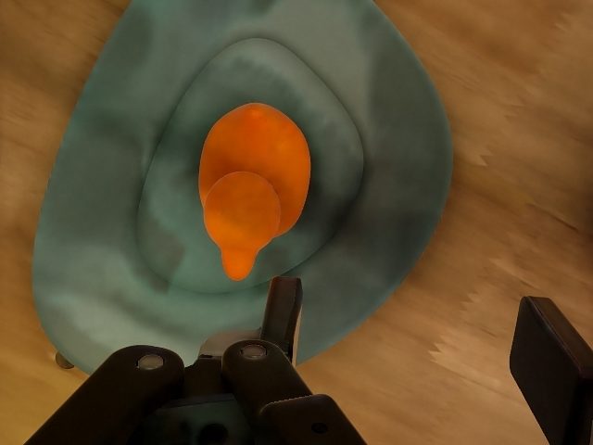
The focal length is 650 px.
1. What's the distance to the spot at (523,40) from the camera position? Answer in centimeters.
22.1
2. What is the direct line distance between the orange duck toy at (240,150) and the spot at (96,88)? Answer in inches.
2.0
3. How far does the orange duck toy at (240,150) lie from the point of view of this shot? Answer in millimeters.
208
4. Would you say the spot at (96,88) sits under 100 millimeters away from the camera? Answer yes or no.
No.
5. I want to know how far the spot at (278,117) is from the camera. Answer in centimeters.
20.8
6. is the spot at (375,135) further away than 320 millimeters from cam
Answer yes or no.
No.
